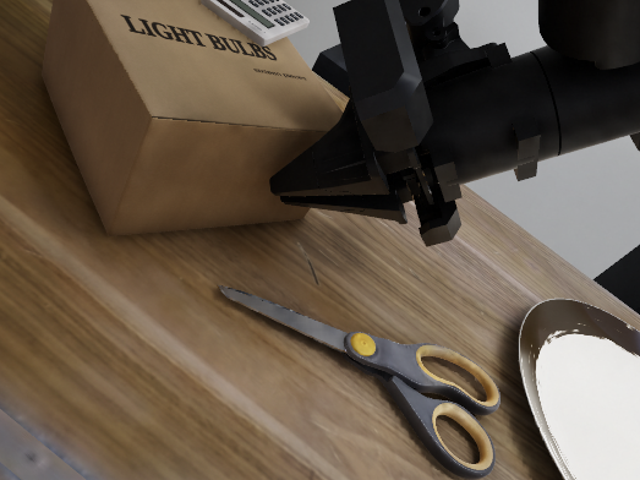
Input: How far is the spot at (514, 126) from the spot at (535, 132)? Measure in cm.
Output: 1.0 cm.
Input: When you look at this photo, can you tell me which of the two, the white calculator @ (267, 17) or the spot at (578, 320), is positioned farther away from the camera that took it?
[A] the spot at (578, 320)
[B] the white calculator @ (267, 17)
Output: A
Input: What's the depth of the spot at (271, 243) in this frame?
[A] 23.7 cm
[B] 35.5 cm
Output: B
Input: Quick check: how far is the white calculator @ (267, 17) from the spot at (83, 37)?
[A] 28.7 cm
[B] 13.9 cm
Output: B
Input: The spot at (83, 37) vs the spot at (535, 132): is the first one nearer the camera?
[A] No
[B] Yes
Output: A
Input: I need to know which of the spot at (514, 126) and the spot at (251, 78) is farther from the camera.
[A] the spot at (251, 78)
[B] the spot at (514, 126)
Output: A
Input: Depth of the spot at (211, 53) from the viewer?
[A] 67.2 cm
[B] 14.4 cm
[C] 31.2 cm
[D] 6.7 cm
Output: C
